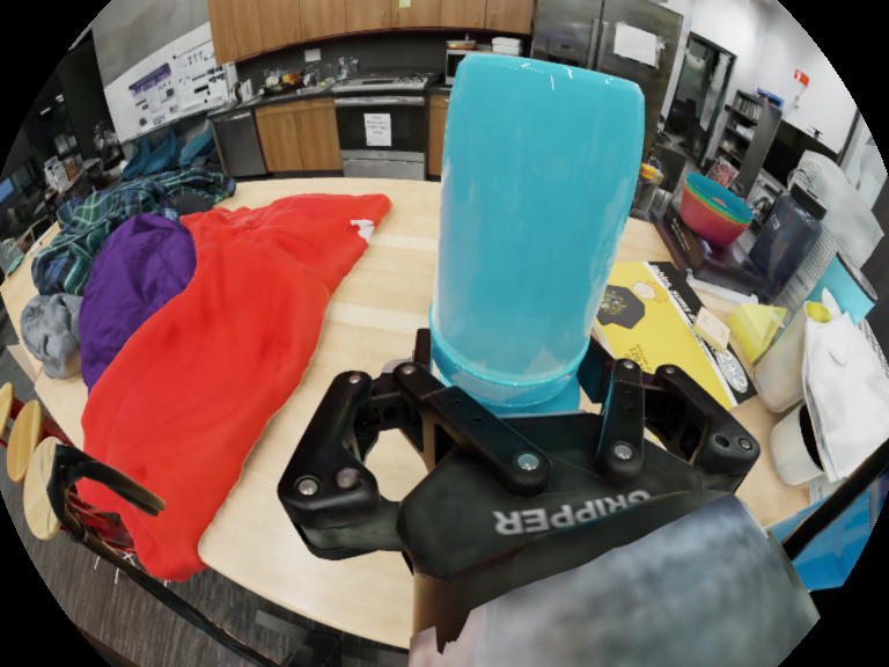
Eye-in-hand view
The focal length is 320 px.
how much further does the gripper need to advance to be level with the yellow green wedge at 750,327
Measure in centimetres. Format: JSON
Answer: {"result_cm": 10.6}
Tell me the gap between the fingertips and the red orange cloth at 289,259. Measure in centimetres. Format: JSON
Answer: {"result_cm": 26.1}
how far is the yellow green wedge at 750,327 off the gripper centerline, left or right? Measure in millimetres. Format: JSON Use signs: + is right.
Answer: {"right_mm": 368}
